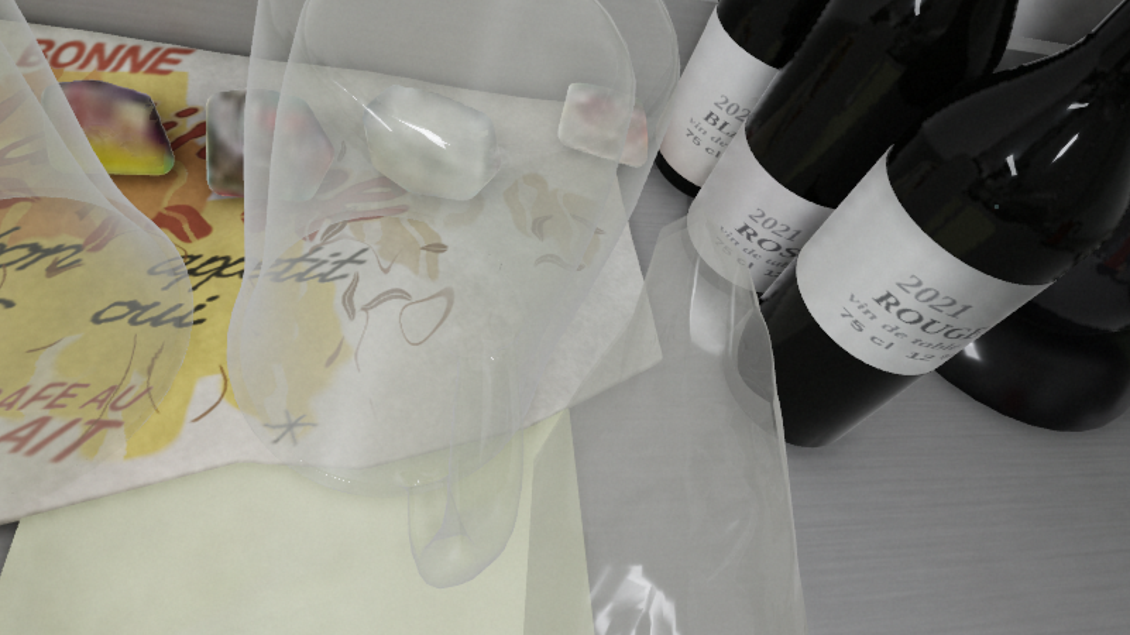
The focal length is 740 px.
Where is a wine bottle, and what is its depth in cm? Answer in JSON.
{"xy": [944, 215], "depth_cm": 25.5}
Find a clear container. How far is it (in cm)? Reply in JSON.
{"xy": [398, 35], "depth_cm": 16.1}
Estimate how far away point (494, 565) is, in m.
0.295
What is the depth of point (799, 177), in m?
0.348
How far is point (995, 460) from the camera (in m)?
0.396
